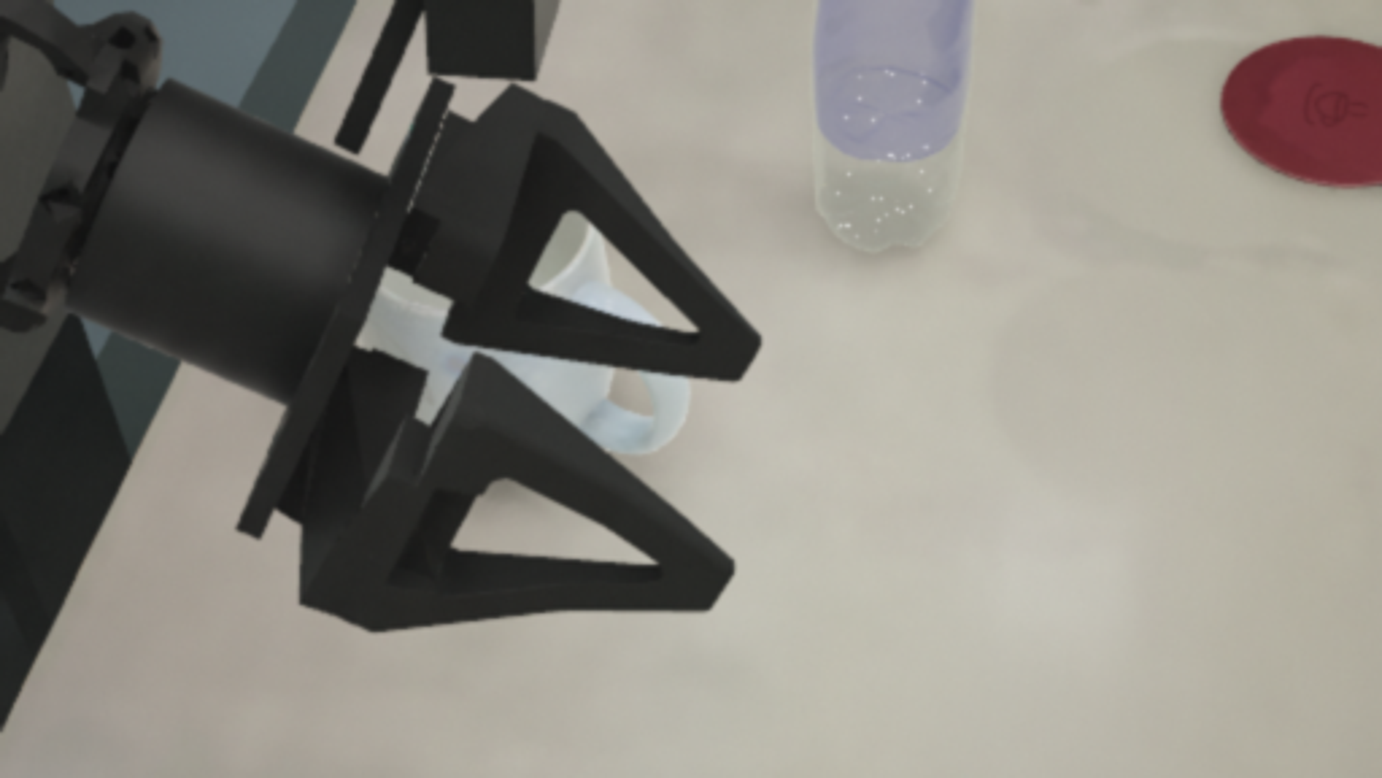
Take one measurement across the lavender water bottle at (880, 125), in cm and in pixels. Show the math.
Physical size ≈ 5.7 cm
Edges: (813, 125), (965, 125)
Size in pixels = 965 - 813 = 152 px
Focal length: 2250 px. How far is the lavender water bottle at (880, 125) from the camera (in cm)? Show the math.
Distance = focal length * physical size / size in pixels = 2250 * 5.7 / 152 = 84.4 cm
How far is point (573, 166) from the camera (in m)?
0.54
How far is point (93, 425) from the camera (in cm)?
109.0
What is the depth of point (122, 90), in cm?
47.2
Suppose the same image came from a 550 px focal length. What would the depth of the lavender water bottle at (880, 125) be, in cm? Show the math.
Distance = focal length * physical size / size in pixels = 550 * 5.7 / 152 = 20.6 cm
